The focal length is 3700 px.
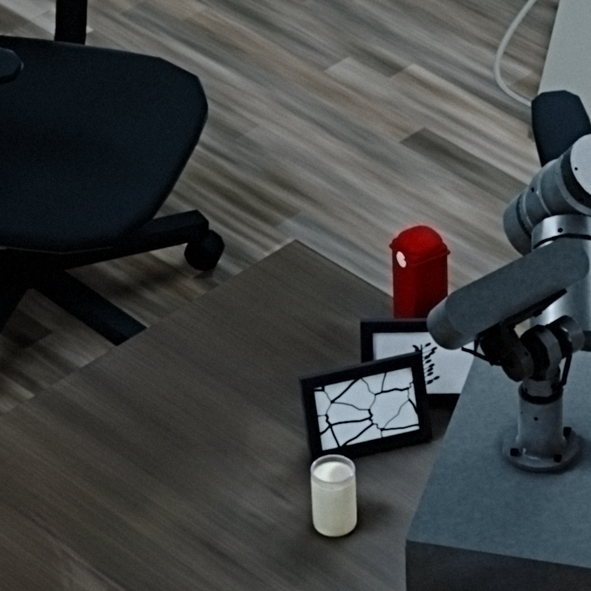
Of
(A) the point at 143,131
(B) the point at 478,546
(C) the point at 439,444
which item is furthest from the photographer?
(A) the point at 143,131

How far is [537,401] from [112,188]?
2279 millimetres

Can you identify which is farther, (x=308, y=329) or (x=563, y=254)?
(x=308, y=329)

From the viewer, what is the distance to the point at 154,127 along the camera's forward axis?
18.398 ft

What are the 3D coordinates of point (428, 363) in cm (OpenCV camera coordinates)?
(16.1, 8.3, 448.3)

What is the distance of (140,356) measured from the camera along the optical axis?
4603 millimetres

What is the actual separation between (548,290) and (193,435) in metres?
1.304

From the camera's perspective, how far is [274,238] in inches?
237.62

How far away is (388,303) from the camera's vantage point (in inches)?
183.81

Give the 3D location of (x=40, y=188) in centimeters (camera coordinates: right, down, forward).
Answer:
(-37.9, -15.8, 549.2)

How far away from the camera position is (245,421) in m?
4.493

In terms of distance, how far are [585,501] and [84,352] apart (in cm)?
263.8

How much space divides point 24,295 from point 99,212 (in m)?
0.523

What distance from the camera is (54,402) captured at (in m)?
4.536

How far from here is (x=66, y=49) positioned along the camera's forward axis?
5793 mm

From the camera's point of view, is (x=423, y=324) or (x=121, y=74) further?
(x=121, y=74)

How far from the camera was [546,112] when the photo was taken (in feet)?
16.945
